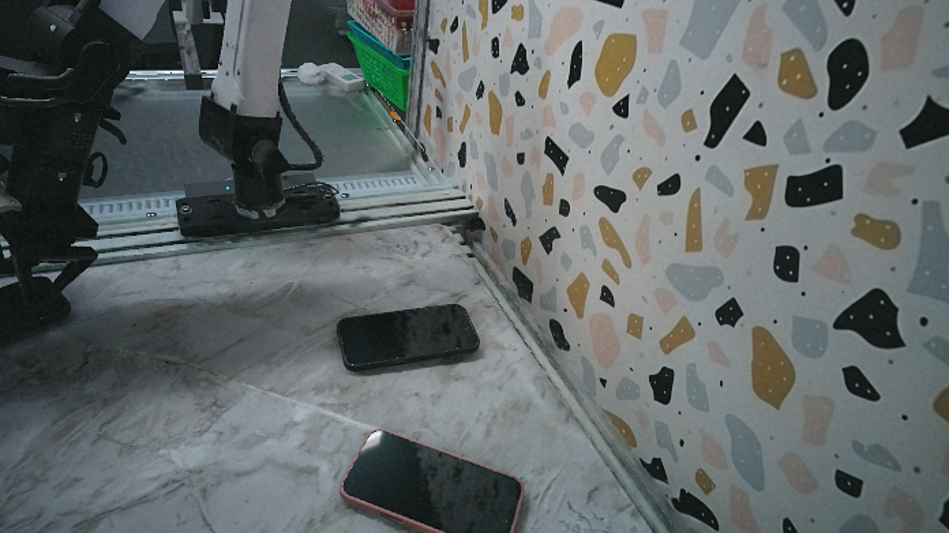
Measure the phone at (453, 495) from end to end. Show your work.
Actual size: about 14.6 cm
Endpoints: (355, 459), (515, 518)
Size in the image = sqrt((515 - 355)^2 + (518 - 459)^2) = 171 px
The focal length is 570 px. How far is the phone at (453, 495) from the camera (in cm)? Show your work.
Depth = focal length * actual size / size in the image = 570 * 14.6 / 171 = 48.7 cm
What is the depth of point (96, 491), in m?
0.459
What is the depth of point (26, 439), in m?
0.485
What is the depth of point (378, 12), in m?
1.037
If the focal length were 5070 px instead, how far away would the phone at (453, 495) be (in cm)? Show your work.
Depth = focal length * actual size / size in the image = 5070 * 14.6 / 171 = 432.9 cm
